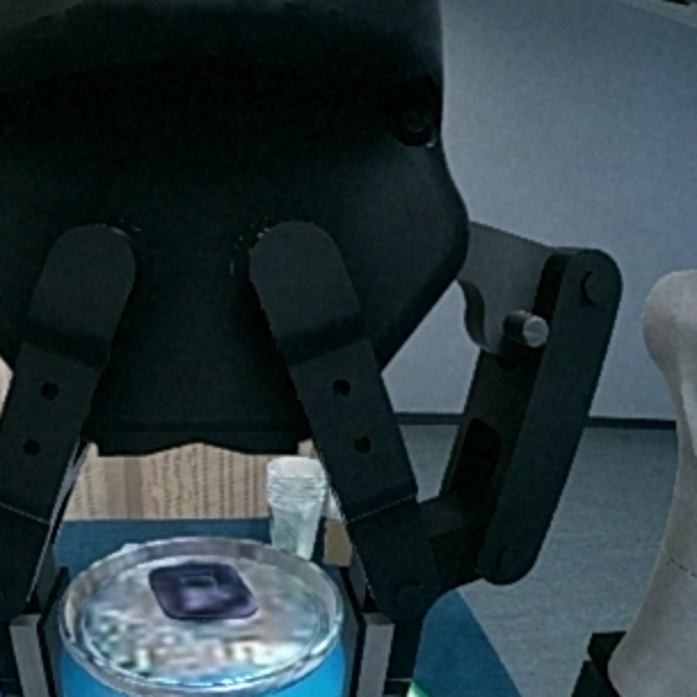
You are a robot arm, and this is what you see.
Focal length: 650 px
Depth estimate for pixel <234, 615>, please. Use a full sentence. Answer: Measured from the camera, pixel <234, 615> is 0.106 metres away.
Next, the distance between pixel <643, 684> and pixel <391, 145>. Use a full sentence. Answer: A straight line from pixel <643, 684> to pixel <391, 145> would be 0.590 metres long.
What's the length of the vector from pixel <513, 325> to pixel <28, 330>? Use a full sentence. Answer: The distance from pixel <513, 325> to pixel <28, 330> is 0.073 metres.
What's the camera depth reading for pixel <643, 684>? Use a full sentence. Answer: Pixel <643, 684> has a depth from the camera of 0.503 metres.
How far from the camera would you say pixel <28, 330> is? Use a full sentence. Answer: Measured from the camera, pixel <28, 330> is 0.079 metres away.
